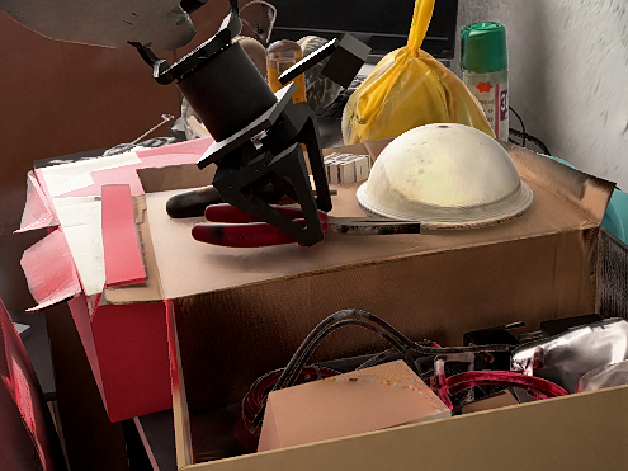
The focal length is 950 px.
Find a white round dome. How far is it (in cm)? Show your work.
Position in the image: (475, 183)
Edge pixels: (369, 176), (518, 176)
Size in the image = 518 - 369 = 149 px
Real size ~ 11.8 cm
Depth = focal length * real size / size in the image = 950 * 11.8 / 149 = 75.2 cm
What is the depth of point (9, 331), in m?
0.900
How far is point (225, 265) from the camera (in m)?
0.727
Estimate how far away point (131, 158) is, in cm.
103.8
